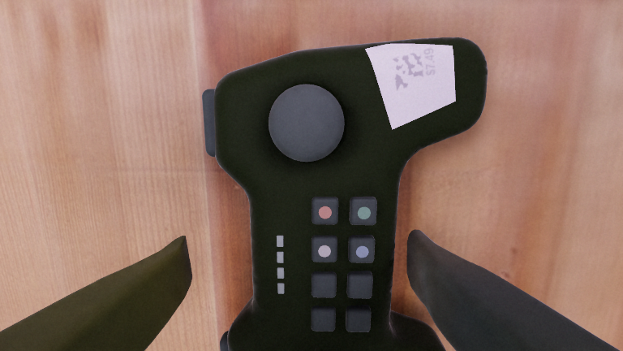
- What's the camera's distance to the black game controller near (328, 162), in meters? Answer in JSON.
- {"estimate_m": 0.086}
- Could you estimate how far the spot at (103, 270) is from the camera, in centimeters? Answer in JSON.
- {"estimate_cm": 14.0}
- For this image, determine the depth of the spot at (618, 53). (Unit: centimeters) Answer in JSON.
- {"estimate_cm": 11.3}
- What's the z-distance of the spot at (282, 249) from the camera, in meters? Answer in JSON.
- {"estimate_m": 0.093}
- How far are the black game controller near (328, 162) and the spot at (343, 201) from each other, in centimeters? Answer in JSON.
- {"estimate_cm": 1.4}
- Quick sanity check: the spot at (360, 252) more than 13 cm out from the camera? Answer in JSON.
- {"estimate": false}
